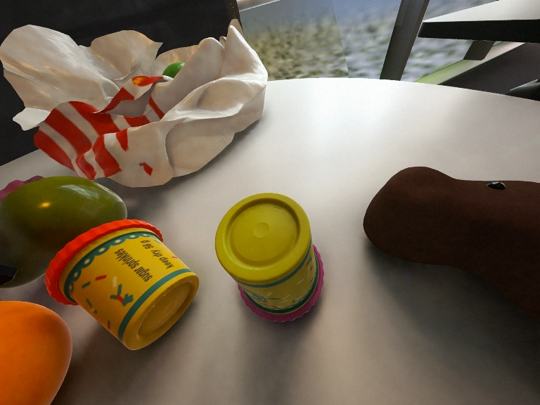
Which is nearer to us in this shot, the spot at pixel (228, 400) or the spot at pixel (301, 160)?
Should be the spot at pixel (228, 400).
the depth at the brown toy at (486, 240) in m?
0.057 m.
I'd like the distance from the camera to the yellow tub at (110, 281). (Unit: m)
Roughly 0.072 m from the viewpoint.
